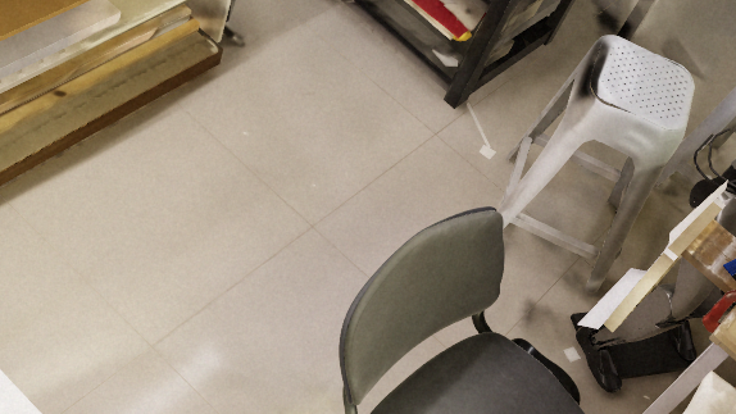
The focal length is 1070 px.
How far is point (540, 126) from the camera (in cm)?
330.6
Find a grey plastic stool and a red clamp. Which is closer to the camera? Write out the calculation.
Grey plastic stool: at (645, 110), depth ≈ 277.6 cm
Red clamp: at (710, 318), depth ≈ 223.4 cm
Depths: 223.4 < 277.6
Closer: red clamp
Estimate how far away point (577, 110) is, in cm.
280.2
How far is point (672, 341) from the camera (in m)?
3.103
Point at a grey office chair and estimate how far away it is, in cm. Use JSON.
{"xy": [440, 282], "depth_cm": 219.6}
